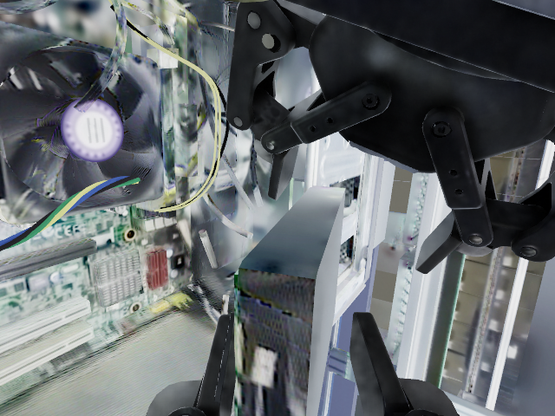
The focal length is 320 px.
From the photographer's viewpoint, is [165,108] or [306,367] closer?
[306,367]

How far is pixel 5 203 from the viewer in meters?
0.13

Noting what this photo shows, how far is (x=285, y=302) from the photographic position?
97 mm

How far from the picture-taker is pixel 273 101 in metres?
0.16

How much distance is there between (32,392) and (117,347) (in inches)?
2.08

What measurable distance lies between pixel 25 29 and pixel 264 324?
0.15 m

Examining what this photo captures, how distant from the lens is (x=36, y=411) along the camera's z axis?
18.1cm

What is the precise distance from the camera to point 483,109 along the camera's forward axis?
0.333 feet

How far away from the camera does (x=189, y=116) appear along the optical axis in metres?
0.26

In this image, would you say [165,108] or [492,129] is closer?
[492,129]

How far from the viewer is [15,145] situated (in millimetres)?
136

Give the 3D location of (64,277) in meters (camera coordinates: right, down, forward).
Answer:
(-0.145, 0.048, 0.219)

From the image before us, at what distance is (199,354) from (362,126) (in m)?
0.20

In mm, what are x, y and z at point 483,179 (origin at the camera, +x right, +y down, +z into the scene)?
(80, -11, 124)

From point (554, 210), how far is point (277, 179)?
4.59 inches

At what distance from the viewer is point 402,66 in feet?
0.34

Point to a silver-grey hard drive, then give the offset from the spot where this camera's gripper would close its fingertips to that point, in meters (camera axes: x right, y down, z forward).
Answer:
(270, 368), offset (-0.008, 0.006, -0.015)

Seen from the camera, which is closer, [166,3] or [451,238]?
[451,238]
